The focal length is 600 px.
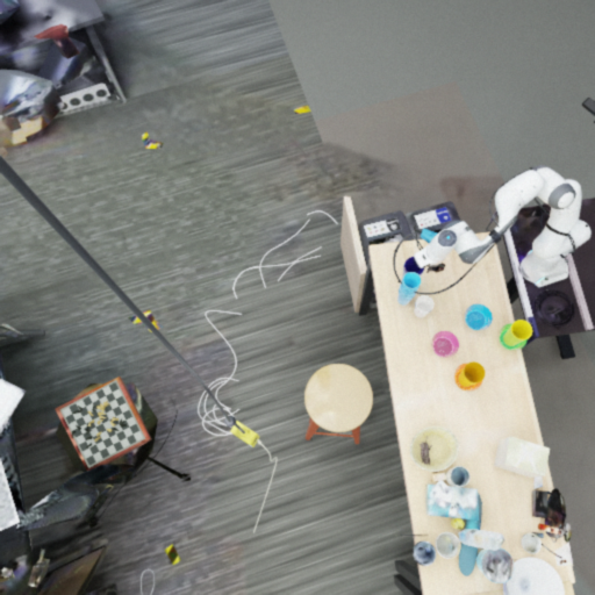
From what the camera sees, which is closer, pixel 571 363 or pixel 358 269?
pixel 358 269

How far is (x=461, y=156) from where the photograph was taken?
404.7 centimetres

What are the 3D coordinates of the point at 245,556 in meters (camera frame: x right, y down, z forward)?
(-0.284, 1.419, 3.272)

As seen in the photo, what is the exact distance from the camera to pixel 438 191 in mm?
3966

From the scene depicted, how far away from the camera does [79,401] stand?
308.9 cm

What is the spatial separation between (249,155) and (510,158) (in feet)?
5.819

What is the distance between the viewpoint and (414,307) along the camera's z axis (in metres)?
2.716

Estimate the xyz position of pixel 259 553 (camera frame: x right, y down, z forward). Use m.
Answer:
(-0.207, 1.407, 3.274)

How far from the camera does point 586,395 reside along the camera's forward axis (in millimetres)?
3511

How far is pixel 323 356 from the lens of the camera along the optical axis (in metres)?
3.623

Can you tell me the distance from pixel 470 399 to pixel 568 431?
4.088 feet

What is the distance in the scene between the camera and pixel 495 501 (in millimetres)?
2438

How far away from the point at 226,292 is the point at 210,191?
2.400 feet

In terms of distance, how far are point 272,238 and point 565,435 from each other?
2120 millimetres

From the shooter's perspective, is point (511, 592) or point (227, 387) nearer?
point (511, 592)

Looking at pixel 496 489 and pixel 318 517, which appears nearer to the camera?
pixel 496 489

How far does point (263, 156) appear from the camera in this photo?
160.67 inches
